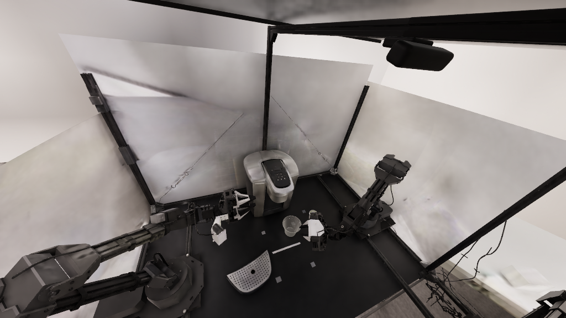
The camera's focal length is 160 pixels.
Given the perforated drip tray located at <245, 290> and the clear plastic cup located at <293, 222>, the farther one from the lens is the clear plastic cup.
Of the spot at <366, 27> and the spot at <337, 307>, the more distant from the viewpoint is the spot at <337, 307>.
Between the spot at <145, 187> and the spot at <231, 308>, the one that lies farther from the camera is the spot at <145, 187>.
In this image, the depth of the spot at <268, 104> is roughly 78 centimeters.
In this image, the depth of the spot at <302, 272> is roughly 72 centimeters.
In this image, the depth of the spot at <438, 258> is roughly 71 centimeters.
